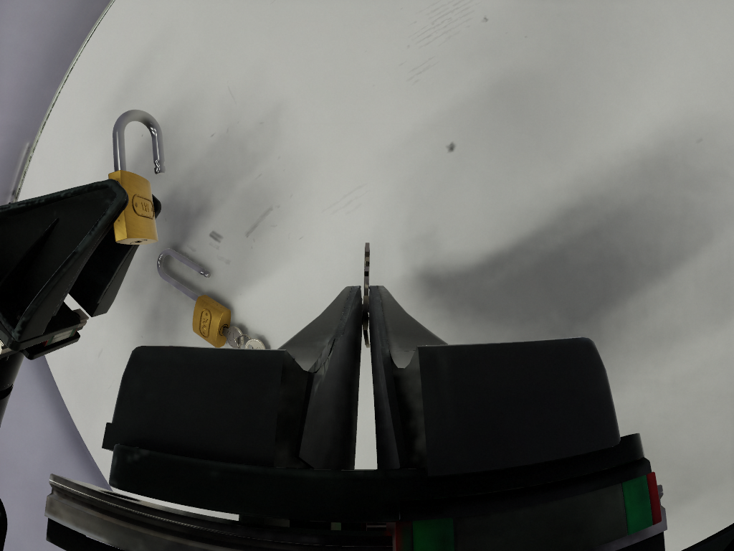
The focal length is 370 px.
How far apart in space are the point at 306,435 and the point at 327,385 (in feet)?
0.06

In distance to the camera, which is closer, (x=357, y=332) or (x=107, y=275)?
(x=357, y=332)

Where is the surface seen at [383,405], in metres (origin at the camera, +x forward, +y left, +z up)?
(0.075, -0.003, -0.028)

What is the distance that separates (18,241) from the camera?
0.12 metres

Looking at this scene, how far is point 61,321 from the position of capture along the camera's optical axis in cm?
14.3

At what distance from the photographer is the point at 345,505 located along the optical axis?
0.03m

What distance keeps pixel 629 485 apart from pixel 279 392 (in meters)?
0.04

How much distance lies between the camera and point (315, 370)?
0.190ft

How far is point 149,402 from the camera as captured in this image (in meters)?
0.03

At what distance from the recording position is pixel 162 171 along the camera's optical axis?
15.7 cm

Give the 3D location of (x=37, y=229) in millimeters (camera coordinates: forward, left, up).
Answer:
(119, 150, 21)

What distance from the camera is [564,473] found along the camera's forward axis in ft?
0.09

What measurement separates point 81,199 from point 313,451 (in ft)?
0.50

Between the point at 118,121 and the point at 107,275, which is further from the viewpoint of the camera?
the point at 107,275

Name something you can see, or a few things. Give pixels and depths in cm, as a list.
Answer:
- silver keys [236, 333]: 23.5 cm
- key [365, 300]: 14.4 cm
- brass padlock [143, 214]: 14.8 cm

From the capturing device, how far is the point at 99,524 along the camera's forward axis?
2.9 cm
